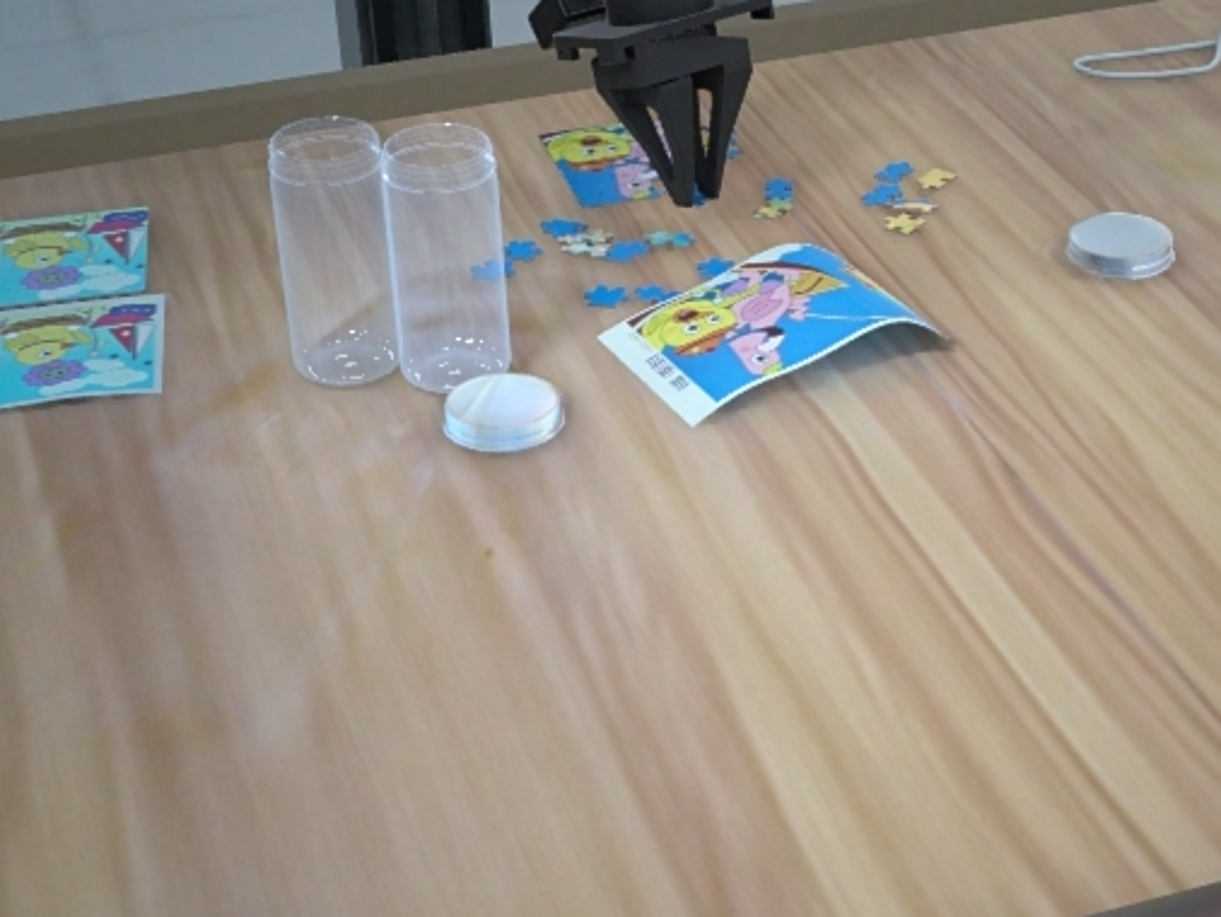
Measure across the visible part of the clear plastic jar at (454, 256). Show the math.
Actual size ~ 5.5 cm
Endpoints: (388, 263), (504, 251)
Size in pixels = sqrt((504 - 388)**2 + (263 - 251)**2) = 117 px
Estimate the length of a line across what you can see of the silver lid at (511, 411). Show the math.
Actual size ~ 5.6 cm
Endpoints: (444, 411), (564, 411)
Size in pixels = 564 - 444 = 120 px
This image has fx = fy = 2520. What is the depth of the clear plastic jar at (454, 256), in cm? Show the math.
Distance from the camera = focal length * actual size / size in pixels = 2520 * 5.5 / 117 = 118.5 cm
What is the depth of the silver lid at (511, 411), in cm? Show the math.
Distance from the camera = focal length * actual size / size in pixels = 2520 * 5.6 / 120 = 117.6 cm
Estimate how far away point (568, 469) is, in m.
1.17
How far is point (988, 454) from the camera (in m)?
1.17
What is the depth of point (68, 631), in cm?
106.4
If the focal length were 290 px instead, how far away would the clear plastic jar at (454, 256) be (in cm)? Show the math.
Distance from the camera = focal length * actual size / size in pixels = 290 * 5.5 / 117 = 13.6 cm
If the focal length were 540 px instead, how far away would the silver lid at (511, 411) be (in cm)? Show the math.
Distance from the camera = focal length * actual size / size in pixels = 540 * 5.6 / 120 = 25.2 cm
